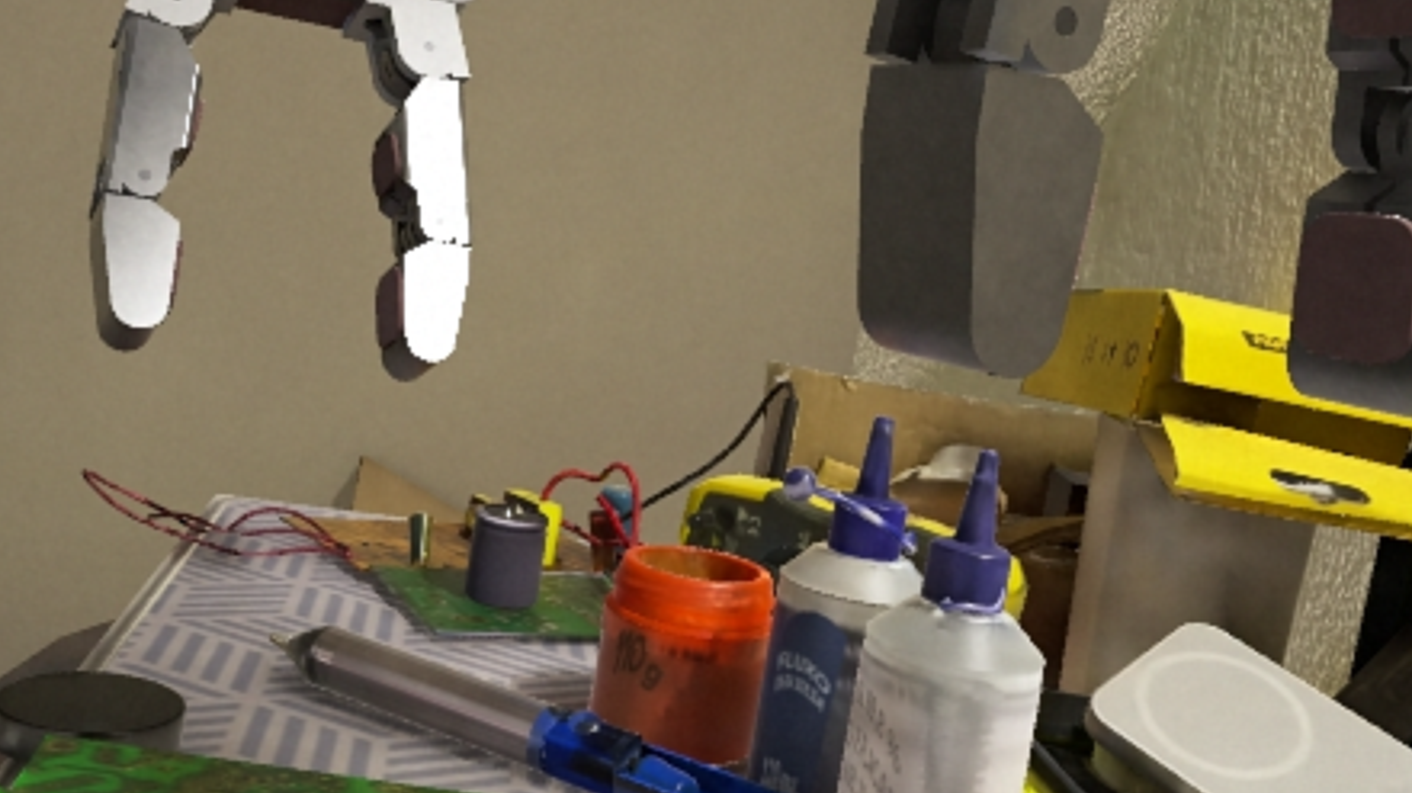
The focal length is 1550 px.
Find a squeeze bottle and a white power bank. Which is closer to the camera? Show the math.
Squeeze bottle: at (980, 701), depth ~ 42.5 cm
White power bank: at (1179, 717), depth ~ 53.0 cm
Comparison: 42.5 < 53.0
Closer: squeeze bottle
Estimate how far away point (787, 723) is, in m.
0.492
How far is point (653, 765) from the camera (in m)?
0.499
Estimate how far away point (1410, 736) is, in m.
0.553
